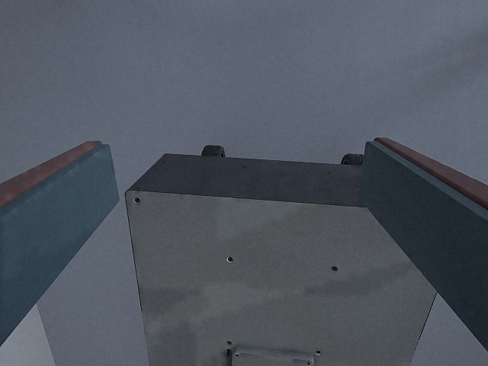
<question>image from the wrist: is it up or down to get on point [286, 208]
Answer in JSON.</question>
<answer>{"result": "down"}</answer>
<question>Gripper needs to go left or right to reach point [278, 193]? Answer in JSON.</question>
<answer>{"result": "right"}</answer>
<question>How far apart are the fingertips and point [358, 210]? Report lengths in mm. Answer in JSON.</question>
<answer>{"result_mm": 433}</answer>
